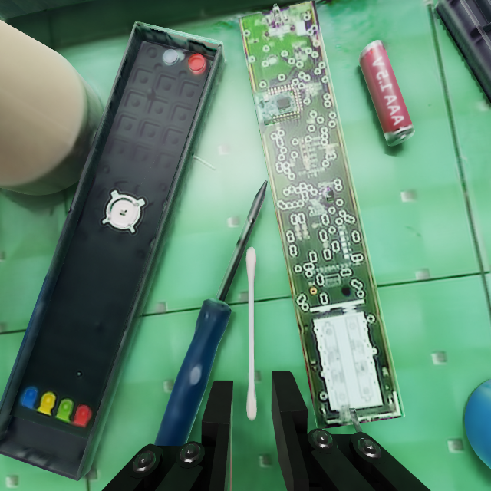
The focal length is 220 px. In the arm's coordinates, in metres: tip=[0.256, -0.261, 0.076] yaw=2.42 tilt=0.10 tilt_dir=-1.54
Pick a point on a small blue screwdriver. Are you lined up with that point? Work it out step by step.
Small blue screwdriver: at (195, 383)
Going straight down, the gripper lands at: (253, 372)
Offset right in the image ≈ -0.024 m
Offset up in the image ≈ -0.003 m
Image right, in the arm's axes = (cos(yaw), sin(yaw)) = (cos(2.42), sin(2.42)) = (-0.751, 0.661)
Image up, in the arm's axes = (-sin(yaw), cos(yaw)) = (-0.661, -0.751)
Move = offset right × image right + offset up × image up = -0.024 × (-0.751, 0.661) + (-0.003) × (-0.661, -0.751) = (0.020, -0.014) m
Target = tip + move = (0.256, -0.261) + (0.020, -0.014) = (0.276, -0.275) m
Distance to move = √(0.020² + (-0.014)²) = 0.024 m
Lined up (within 0.02 m)? 0.024 ≥ 0.02, so no
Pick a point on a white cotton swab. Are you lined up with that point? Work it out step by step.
White cotton swab: at (252, 415)
Going straight down, the gripper lands at: (253, 372)
Offset right in the image ≈ 0.000 m
Offset up in the image ≈ -0.018 m
Image right, in the arm's axes = (cos(yaw), sin(yaw)) = (cos(2.42), sin(2.42)) = (-0.751, 0.661)
Image up, in the arm's axes = (-sin(yaw), cos(yaw)) = (-0.661, -0.751)
Move = offset right × image right + offset up × image up = 0.000 × (-0.751, 0.661) + (-0.018) × (-0.661, -0.751) = (0.012, 0.014) m
Target = tip + move = (0.256, -0.261) + (0.012, 0.014) = (0.268, -0.247) m
Distance to move = √(0.012² + 0.014²) = 0.018 m
Lined up (within 0.02 m)? 0.018 < 0.02, so yes
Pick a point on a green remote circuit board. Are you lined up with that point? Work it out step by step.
Green remote circuit board: at (306, 160)
Going straight down, the gripper lands at: (253, 372)
Offset right in the image ≈ 0.024 m
Offset up in the image ≈ 0.094 m
Image right, in the arm's axes = (cos(yaw), sin(yaw)) = (cos(2.42), sin(2.42)) = (-0.751, 0.661)
Image up, in the arm's axes = (-sin(yaw), cos(yaw)) = (-0.661, -0.751)
Move = offset right × image right + offset up × image up = 0.024 × (-0.751, 0.661) + 0.094 × (-0.661, -0.751) = (-0.080, -0.055) m
Target = tip + move = (0.256, -0.261) + (-0.080, -0.055) = (0.176, -0.316) m
Distance to move = √((-0.080)² + (-0.055)²) = 0.097 m
Lined up (within 0.02 m)? 0.097 ≥ 0.02, so no
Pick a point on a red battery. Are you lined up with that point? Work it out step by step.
Red battery: at (378, 65)
Going straight down, the gripper lands at: (253, 372)
Offset right in the image ≈ 0.054 m
Offset up in the image ≈ 0.131 m
Image right, in the arm's axes = (cos(yaw), sin(yaw)) = (cos(2.42), sin(2.42)) = (-0.751, 0.661)
Image up, in the arm's axes = (-sin(yaw), cos(yaw)) = (-0.661, -0.751)
Move = offset right × image right + offset up × image up = 0.054 × (-0.751, 0.661) + 0.131 × (-0.661, -0.751) = (-0.127, -0.063) m
Target = tip + move = (0.256, -0.261) + (-0.127, -0.063) = (0.129, -0.324) m
Distance to move = √((-0.127)² + (-0.063)²) = 0.142 m
Lined up (within 0.02 m)? 0.142 ≥ 0.02, so no
